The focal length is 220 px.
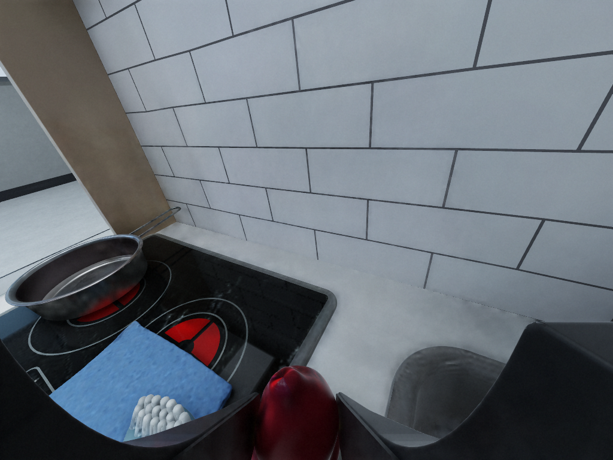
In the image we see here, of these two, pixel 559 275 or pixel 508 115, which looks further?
pixel 559 275

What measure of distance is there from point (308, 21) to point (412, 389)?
0.22 meters

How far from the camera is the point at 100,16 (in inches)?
8.25

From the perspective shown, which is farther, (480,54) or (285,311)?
(285,311)

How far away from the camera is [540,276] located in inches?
5.52

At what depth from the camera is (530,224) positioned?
0.13 m

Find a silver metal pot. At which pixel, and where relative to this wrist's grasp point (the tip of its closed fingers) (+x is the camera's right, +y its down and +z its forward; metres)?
(114, 268), offset (-0.209, -0.039, 0.143)

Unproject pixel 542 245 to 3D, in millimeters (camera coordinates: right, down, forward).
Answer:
(139, 9, 132)

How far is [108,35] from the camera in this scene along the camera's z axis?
8.53 inches

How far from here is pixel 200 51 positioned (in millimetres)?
177

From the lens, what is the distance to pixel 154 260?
0.843 ft

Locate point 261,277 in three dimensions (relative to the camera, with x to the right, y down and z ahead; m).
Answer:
(-0.043, 0.045, 0.214)

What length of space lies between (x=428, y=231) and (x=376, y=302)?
0.07 meters

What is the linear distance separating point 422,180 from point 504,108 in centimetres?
5.0

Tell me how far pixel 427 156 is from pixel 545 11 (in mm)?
68

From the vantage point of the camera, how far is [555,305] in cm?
14.5

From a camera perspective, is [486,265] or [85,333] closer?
[486,265]

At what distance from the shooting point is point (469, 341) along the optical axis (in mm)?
147
